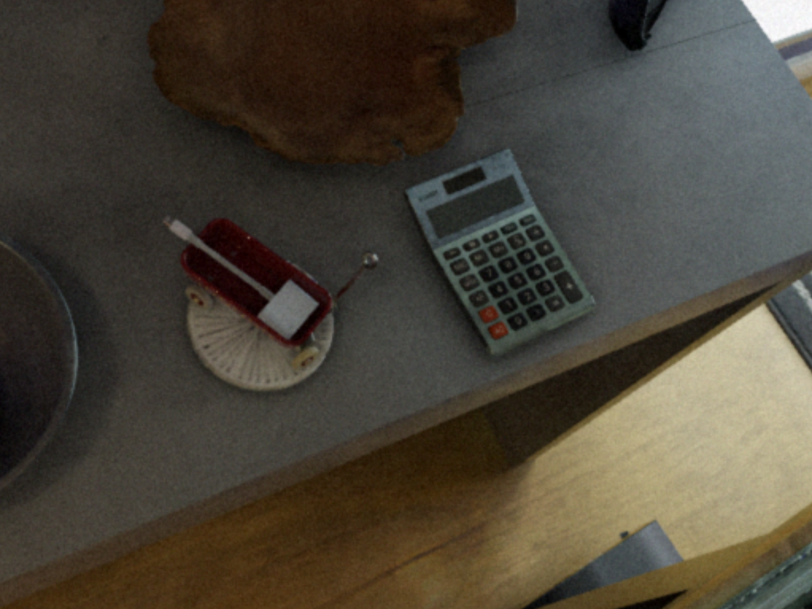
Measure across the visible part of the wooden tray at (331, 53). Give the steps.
True span ≈ 23.8 cm
Edge pixels: (149, 56), (458, 56)
Apparent span = 458 - 149 = 309 px
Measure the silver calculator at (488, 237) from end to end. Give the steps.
True span ≈ 14.2 cm
Edge pixels: (450, 170), (542, 333)
Apparent span = √((542 - 450)² + (333 - 170)²) = 187 px
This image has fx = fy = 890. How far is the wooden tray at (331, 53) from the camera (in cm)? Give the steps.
Depth = focal length · true span / apparent span = 890 · 23.8 / 309 = 68.6 cm
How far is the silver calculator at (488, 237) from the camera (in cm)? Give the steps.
Depth = focal length · true span / apparent span = 890 · 14.2 / 187 = 67.6 cm
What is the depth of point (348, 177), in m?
0.690
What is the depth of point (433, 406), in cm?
64.1
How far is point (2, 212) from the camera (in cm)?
63.0
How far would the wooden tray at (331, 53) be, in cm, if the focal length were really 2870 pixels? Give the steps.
Depth = focal length · true span / apparent span = 2870 · 23.8 / 309 = 221.1 cm
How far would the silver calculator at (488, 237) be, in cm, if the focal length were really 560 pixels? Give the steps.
Depth = focal length · true span / apparent span = 560 · 14.2 / 187 = 42.5 cm
